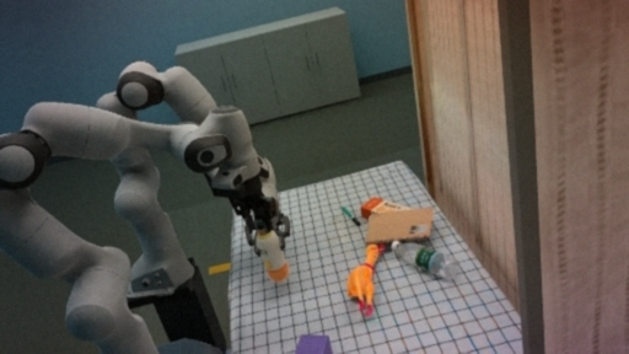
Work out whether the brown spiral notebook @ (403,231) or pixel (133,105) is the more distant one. the brown spiral notebook @ (403,231)
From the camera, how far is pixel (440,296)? approx. 1.44 m
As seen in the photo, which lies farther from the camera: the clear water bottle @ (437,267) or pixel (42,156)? the clear water bottle @ (437,267)
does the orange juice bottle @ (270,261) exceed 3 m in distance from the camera no
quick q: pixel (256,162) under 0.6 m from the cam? no
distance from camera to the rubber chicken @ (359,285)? approx. 1.46 m
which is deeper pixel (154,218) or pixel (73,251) pixel (154,218)
